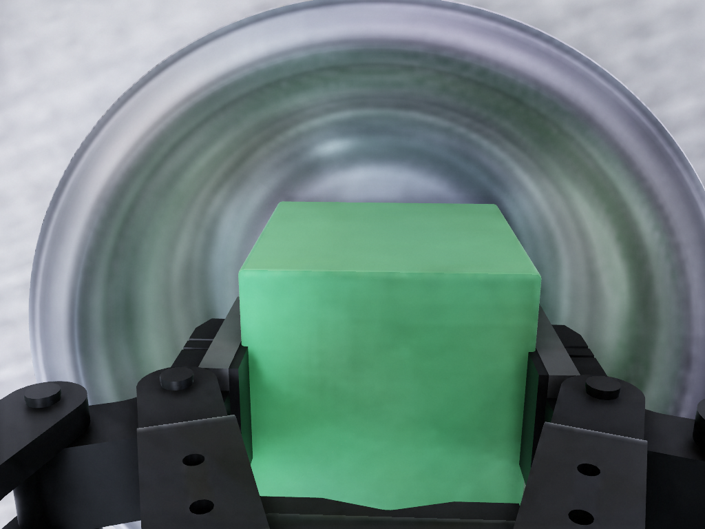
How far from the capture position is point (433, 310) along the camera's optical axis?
125 millimetres

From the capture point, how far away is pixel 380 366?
0.422 feet

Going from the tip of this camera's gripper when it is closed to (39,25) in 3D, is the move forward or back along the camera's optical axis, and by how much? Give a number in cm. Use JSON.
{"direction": "forward", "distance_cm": 2.2}

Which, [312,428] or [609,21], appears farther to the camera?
[609,21]

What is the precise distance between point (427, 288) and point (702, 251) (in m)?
0.050

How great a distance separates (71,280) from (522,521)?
100 millimetres

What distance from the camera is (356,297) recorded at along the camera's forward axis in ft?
0.410

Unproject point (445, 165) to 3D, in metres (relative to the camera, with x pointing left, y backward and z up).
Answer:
(-0.021, -0.173, 0.023)

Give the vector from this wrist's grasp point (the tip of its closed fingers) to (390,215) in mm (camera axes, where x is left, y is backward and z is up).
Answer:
(-1, -6, 28)

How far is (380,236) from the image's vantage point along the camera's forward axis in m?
0.144

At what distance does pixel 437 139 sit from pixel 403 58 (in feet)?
0.136

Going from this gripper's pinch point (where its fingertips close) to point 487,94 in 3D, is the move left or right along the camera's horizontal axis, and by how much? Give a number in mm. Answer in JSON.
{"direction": "right", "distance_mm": 18}

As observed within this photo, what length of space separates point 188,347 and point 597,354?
3.45 inches

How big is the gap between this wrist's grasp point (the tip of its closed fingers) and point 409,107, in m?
0.052

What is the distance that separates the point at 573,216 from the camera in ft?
0.520

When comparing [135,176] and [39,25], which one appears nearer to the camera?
[135,176]

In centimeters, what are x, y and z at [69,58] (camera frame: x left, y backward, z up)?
(6.8, -17.8, 4.9)

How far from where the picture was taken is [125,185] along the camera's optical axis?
13.7 centimetres

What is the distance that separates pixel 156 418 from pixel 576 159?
8.9 cm

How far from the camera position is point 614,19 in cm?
17.0

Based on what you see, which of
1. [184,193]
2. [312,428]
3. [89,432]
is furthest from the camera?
[184,193]

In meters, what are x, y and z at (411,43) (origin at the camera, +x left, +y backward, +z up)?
(-0.010, -0.124, 0.037)

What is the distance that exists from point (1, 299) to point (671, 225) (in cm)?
16.4

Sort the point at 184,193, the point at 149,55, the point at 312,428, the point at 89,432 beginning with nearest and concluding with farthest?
the point at 89,432
the point at 312,428
the point at 184,193
the point at 149,55

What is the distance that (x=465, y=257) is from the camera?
0.132 meters

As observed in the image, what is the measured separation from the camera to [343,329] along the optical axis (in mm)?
127
